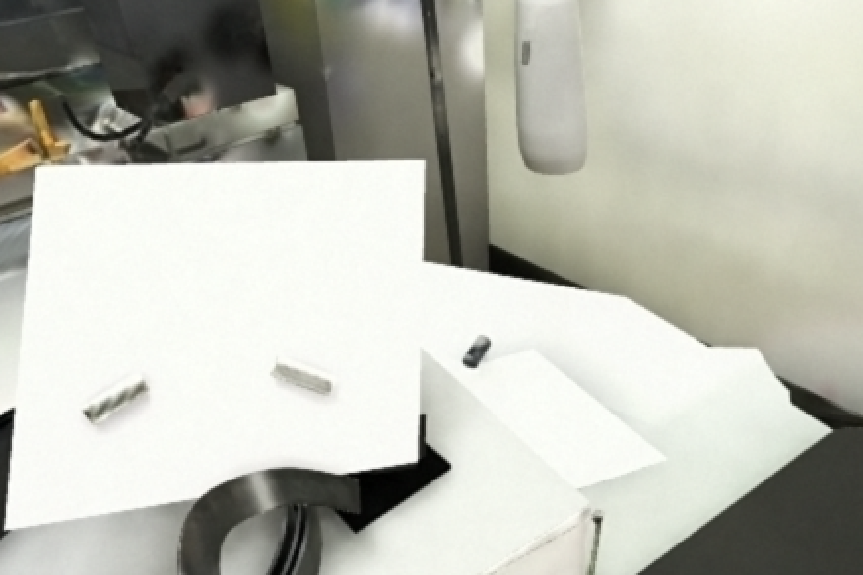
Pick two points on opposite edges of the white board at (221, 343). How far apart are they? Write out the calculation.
Actual size ≈ 22.9 cm
Endpoints: (21, 347), (419, 340)
Size in the image = √((419 - 21)² + (347 - 340)²) = 398 px
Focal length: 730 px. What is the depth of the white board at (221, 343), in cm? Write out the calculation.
Depth = focal length × actual size / size in the image = 730 × 22.9 / 398 = 42.0 cm
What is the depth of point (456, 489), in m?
0.497
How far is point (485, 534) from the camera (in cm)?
46.5
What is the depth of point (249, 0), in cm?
125.1
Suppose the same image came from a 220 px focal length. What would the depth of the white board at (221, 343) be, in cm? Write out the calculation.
Depth = focal length × actual size / size in the image = 220 × 22.9 / 398 = 12.7 cm
